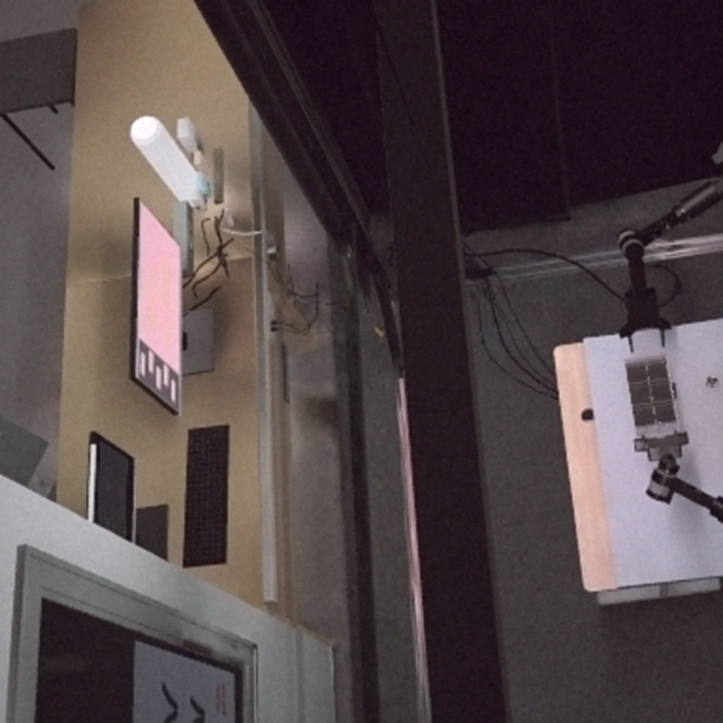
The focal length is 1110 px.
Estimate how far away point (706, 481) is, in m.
3.297
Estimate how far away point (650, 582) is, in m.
3.208
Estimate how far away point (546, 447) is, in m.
4.060
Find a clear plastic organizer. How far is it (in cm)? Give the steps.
Location: (642, 377)
Edge pixels: (646, 354), (659, 436)
Span in pixels = √((659 - 646)² + (436 - 354)²) = 83 px
Physical span ≈ 25.2 cm
Distance from the camera = focal length × physical span / span in pixels = 1110 × 25.2 / 83 = 337.0 cm
